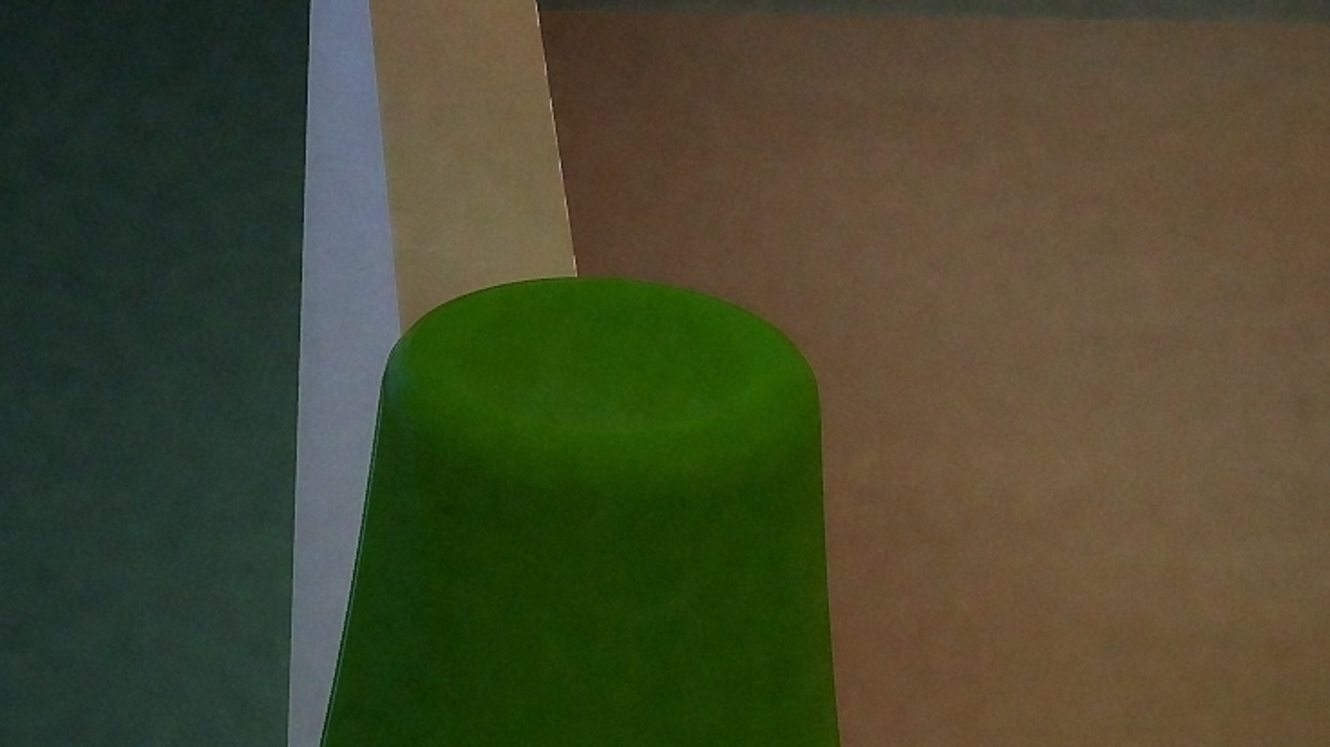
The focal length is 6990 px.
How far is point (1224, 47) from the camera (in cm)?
137.2
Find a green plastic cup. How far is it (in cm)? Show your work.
Position in the image: (657, 700)
Opposite edges: (335, 672), (834, 672)
Apparent size = 834 - 335 = 499 px
True size ~ 6.4 cm
Depth = focal length * true size / apparent size = 6990 * 6.4 / 499 = 89.7 cm
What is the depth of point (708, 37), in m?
1.360
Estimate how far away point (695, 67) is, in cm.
134.6
